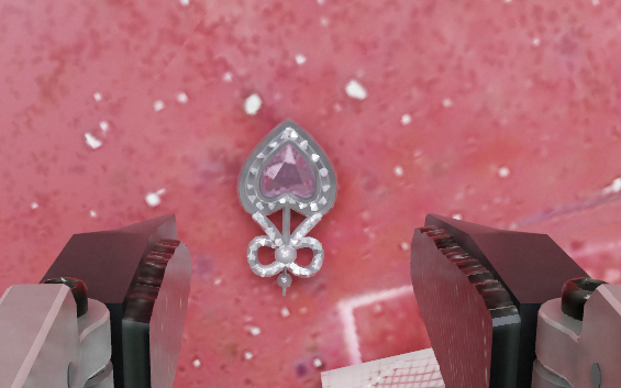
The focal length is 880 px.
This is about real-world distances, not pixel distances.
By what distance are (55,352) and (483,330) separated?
0.173 ft

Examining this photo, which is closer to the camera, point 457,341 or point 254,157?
point 457,341

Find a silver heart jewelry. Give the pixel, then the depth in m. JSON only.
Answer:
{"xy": [264, 173], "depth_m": 0.181}

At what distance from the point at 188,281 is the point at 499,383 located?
6.4 centimetres

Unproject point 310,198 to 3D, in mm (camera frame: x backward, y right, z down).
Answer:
(-183, 0, 1)

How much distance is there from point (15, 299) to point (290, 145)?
0.106m

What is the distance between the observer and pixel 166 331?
4.60 inches

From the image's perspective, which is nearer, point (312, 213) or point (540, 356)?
point (540, 356)

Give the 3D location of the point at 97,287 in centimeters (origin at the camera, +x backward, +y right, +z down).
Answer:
(-10.4, -2.5, 1.1)

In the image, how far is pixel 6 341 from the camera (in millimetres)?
69

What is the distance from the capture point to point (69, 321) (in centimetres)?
8.1

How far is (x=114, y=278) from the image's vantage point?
106mm

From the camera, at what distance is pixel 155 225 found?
0.135m

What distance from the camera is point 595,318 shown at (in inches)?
3.31

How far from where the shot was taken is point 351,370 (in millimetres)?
196

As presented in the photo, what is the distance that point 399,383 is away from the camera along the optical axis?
185 mm
